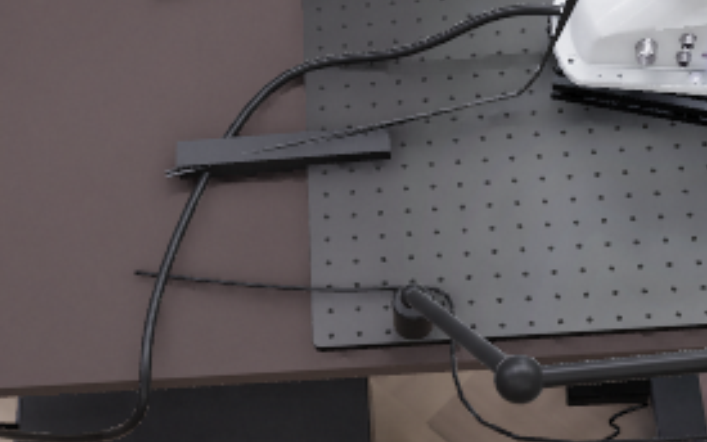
### Tell me the distance from the viewpoint to the point at (672, 155).
A: 0.91 meters
B: 1.58 meters
B

### Of the point at (276, 301) and the point at (692, 379), which has the smaller depth?
A: the point at (692, 379)
B: the point at (276, 301)
B

### The point at (672, 155) is how far from the point at (692, 379)?
A: 0.23 meters
B: 0.41 meters
C: 0.75 meters
C

### How far is the point at (435, 258) from me, looking through this camera?
A: 1.53 meters
B: 0.74 meters
A

### Depth to the point at (132, 376), please.
A: 1.48 meters
B: 2.28 meters
C: 0.96 meters
A

### What's the distance to the point at (266, 276) from the camera position?
A: 0.47 meters
B: 0.85 meters
C: 2.79 meters
D: 1.54 meters
D

### How far is the point at (266, 276) away from the point at (623, 345)?
A: 0.39 meters
B: 0.18 meters
A

